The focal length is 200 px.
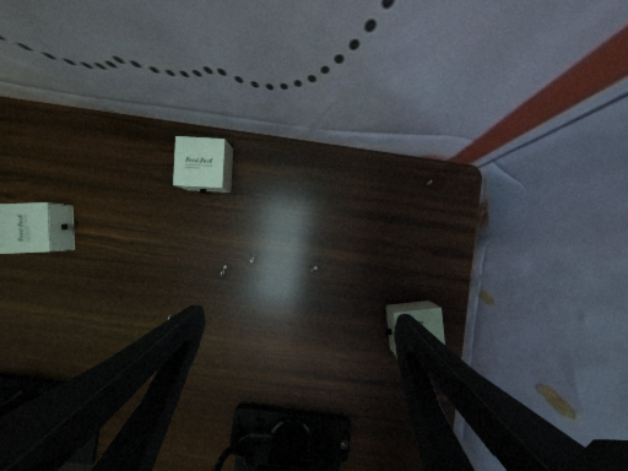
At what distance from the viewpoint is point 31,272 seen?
345 mm

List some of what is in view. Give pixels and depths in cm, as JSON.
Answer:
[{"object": "white jewelry box", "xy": [28, 232], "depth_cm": 31.1}]

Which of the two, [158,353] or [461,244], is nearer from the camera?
[158,353]

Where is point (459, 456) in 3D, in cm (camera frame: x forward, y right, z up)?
(7.0, 5.1, -7.7)

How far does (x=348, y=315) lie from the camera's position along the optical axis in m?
0.353

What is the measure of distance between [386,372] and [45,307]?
0.603 meters

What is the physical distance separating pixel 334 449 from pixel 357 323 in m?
0.212

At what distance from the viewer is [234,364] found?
350mm

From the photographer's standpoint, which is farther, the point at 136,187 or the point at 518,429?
the point at 136,187

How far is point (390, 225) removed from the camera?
13.97 inches

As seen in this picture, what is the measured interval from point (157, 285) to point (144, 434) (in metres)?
0.355

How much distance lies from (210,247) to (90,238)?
8.15 inches

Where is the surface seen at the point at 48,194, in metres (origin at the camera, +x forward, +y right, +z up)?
(0.346, -0.459, 0.071)

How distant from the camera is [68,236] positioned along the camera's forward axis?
33.7 cm

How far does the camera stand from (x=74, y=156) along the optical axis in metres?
0.346

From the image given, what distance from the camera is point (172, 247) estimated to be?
13.73 inches

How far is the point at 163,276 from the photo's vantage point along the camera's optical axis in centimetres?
34.8
